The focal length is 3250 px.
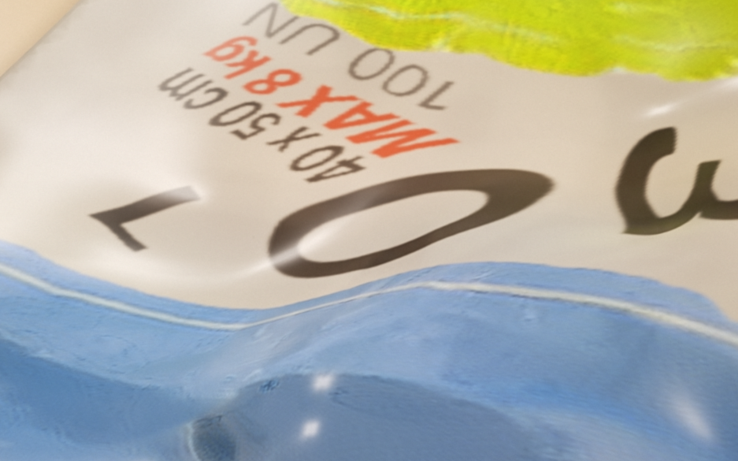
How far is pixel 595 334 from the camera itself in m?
1.11

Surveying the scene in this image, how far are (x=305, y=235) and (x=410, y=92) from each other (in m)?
0.09

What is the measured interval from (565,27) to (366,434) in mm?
272

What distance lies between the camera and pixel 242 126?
1236 mm

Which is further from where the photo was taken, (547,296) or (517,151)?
(517,151)

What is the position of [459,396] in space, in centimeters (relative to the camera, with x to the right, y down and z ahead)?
(3.0, 5.5, 108.2)

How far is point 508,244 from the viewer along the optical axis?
45.69 inches

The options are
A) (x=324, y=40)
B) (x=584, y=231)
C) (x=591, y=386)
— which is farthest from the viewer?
(x=324, y=40)

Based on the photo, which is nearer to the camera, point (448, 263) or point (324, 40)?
point (448, 263)

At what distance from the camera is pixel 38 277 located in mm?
1176

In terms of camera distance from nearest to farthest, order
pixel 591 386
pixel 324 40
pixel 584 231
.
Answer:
pixel 591 386, pixel 584 231, pixel 324 40

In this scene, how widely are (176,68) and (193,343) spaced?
0.515ft

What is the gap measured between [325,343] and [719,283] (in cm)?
14.1

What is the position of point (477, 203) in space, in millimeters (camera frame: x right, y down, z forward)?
(40, -10, 1198)

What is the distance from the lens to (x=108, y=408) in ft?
3.62

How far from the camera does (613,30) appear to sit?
1.28 m

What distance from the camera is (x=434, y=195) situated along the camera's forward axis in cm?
120.8

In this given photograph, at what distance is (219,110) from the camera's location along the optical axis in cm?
124.2

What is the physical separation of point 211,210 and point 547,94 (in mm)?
150

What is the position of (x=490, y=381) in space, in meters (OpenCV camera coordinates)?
(0.041, 0.051, 1.089)

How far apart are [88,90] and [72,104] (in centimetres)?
1.0

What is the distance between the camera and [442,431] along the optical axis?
3.515ft

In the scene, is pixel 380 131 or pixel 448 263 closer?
pixel 448 263
